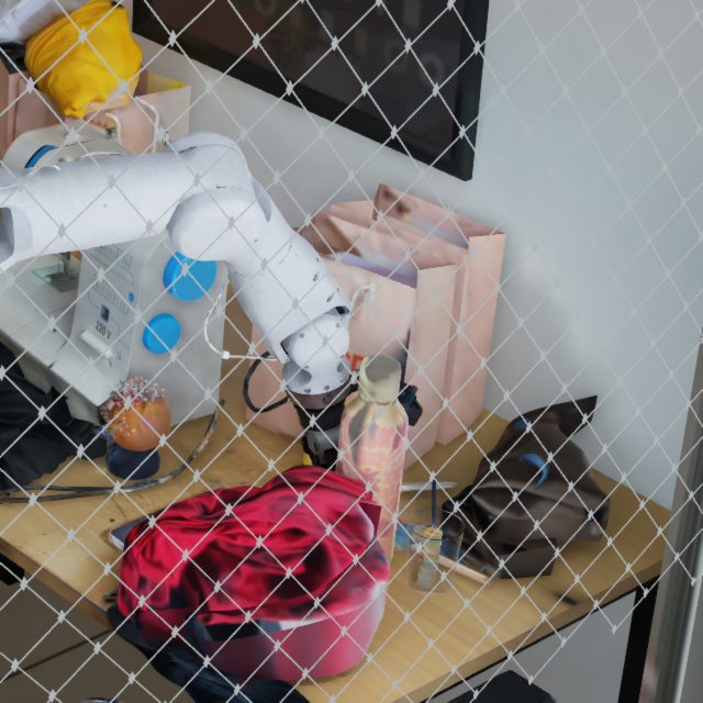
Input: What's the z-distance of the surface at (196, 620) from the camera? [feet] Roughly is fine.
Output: 9 feet
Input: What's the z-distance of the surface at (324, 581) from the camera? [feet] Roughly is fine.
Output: 9 feet
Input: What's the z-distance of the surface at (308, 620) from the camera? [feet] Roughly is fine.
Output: 9 feet
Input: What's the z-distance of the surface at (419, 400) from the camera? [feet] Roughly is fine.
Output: 11 feet
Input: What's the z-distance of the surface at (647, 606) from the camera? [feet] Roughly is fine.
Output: 10 feet
